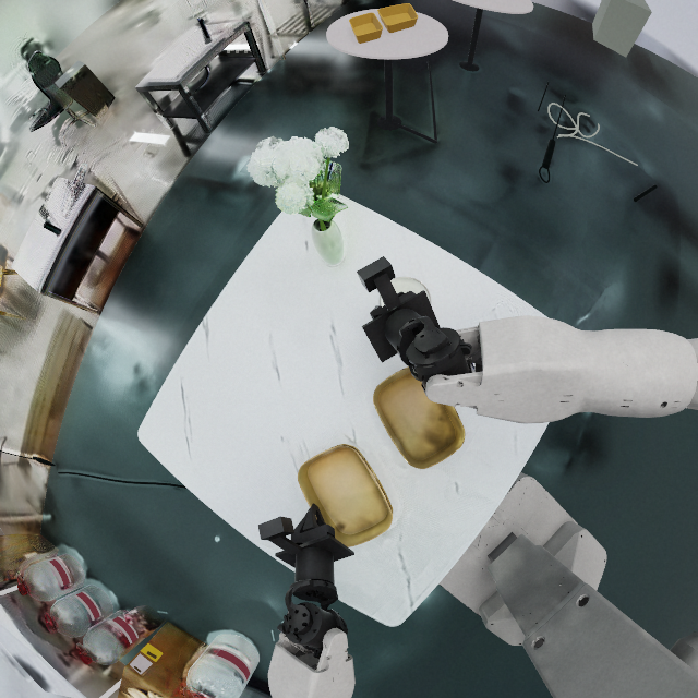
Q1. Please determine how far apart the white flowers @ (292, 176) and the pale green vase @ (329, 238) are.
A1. It comes to 15.3 cm.

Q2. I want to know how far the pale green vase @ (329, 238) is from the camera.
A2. The pale green vase @ (329, 238) sits about 55.6 cm away.

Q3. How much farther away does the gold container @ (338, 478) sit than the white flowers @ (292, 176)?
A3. Roughly 14.8 cm.

